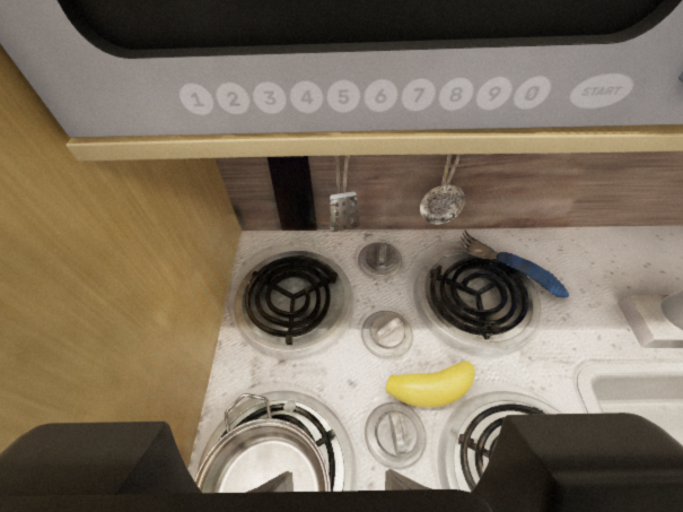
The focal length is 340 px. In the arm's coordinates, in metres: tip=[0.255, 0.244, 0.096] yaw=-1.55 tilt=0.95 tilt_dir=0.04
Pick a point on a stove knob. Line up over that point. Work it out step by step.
Stove knob: at (388, 337)
Going straight down, the gripper lands at: (343, 496)
Error right in the image ≈ 0.050 m
Error up in the image ≈ 0.133 m
Image right, in the arm's axes = (cos(yaw), sin(yaw)) = (cos(-1.55), sin(-1.55)) = (0.021, -1.000)
Image up, in the arm's axes = (-sin(yaw), cos(yaw)) = (1.000, 0.021)
Move = error right × image right + error up × image up = 0.050 × (0.021, -1.000) + 0.133 × (1.000, 0.021) = (0.134, -0.047) m
New position = tip + move = (0.255, 0.244) + (0.134, -0.047) = (0.389, 0.197) m
Length of the move = √(0.134² + (-0.047)²) = 0.142 m
Already lined up (within 0.02 m)? 0.142 ≥ 0.02, so no
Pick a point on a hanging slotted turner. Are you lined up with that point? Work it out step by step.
Hanging slotted turner: at (349, 224)
Going straight down, the gripper lands at: (343, 496)
Error right in the image ≈ 0.013 m
Error up in the image ≈ 0.242 m
Image right, in the arm's axes = (cos(yaw), sin(yaw)) = (cos(-1.55), sin(-1.55)) = (0.021, -1.000)
Image up, in the arm's axes = (-sin(yaw), cos(yaw)) = (1.000, 0.021)
Move = error right × image right + error up × image up = 0.013 × (0.021, -1.000) + 0.242 × (1.000, 0.021) = (0.242, -0.008) m
New position = tip + move = (0.255, 0.244) + (0.242, -0.008) = (0.497, 0.236) m
Length of the move = √(0.242² + (-0.008)²) = 0.242 m
Lined up (within 0.02 m)? 0.242 ≥ 0.02, so no
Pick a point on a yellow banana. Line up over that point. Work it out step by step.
Yellow banana: at (428, 385)
Going straight down, the gripper lands at: (343, 496)
Error right in the image ≈ 0.077 m
Error up in the image ≈ 0.078 m
Image right, in the arm's axes = (cos(yaw), sin(yaw)) = (cos(-1.55), sin(-1.55)) = (0.021, -1.000)
Image up, in the arm's axes = (-sin(yaw), cos(yaw)) = (1.000, 0.021)
Move = error right × image right + error up × image up = 0.077 × (0.021, -1.000) + 0.078 × (1.000, 0.021) = (0.080, -0.075) m
New position = tip + move = (0.255, 0.244) + (0.080, -0.075) = (0.335, 0.169) m
Length of the move = √(0.080² + (-0.075)²) = 0.110 m
Already lined up (within 0.02 m)? 0.110 ≥ 0.02, so no
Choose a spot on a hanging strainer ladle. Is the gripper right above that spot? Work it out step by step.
Hanging strainer ladle: at (438, 189)
Going straight down, the gripper lands at: (343, 496)
Error right in the image ≈ 0.106 m
Error up in the image ≈ 0.258 m
Image right, in the arm's axes = (cos(yaw), sin(yaw)) = (cos(-1.55), sin(-1.55)) = (0.021, -1.000)
Image up, in the arm's axes = (-sin(yaw), cos(yaw)) = (1.000, 0.021)
Move = error right × image right + error up × image up = 0.106 × (0.021, -1.000) + 0.258 × (1.000, 0.021) = (0.260, -0.101) m
New position = tip + move = (0.255, 0.244) + (0.260, -0.101) = (0.515, 0.143) m
Length of the move = √(0.260² + (-0.101)²) = 0.279 m
Lined up (within 0.02 m)? 0.279 ≥ 0.02, so no
